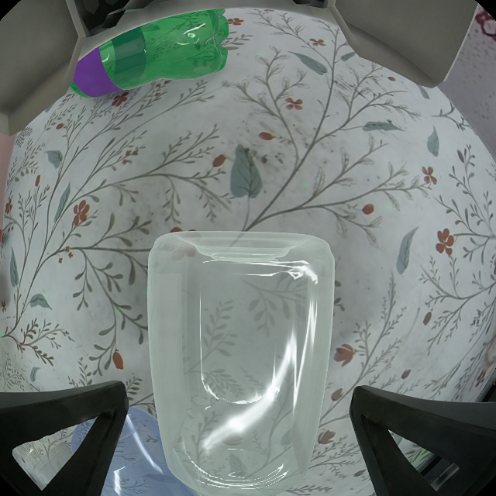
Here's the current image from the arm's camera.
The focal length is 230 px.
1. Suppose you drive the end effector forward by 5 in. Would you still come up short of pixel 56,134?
Nope.
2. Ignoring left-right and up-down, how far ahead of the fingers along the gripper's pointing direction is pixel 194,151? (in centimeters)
5.4 cm.
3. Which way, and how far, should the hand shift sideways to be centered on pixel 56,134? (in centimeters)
Left by 15.7 cm.
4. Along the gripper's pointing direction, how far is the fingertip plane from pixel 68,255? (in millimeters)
46 mm.
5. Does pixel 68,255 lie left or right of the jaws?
Left.
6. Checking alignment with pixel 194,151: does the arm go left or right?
Left.
